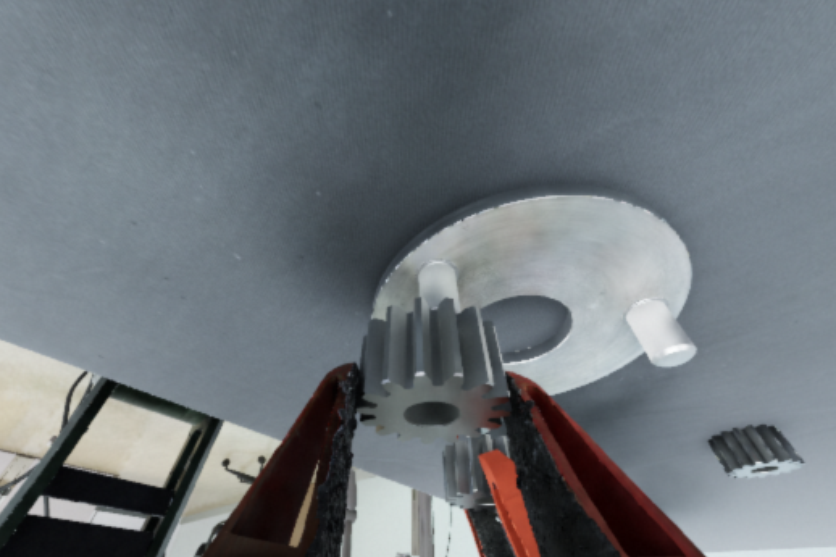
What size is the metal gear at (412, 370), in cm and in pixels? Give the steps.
True size ≈ 3.8 cm
Endpoints: (360, 370), (505, 370)
Apparent size = 505 - 360 = 145 px
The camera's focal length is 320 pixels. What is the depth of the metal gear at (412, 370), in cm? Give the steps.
Distance = focal length * true size / apparent size = 320 * 3.8 / 145 = 8.4 cm
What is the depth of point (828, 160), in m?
0.099
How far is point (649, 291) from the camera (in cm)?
13.1
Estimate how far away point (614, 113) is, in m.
0.092
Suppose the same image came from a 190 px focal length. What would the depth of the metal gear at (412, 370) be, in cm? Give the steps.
Distance = focal length * true size / apparent size = 190 * 3.8 / 145 = 5.0 cm
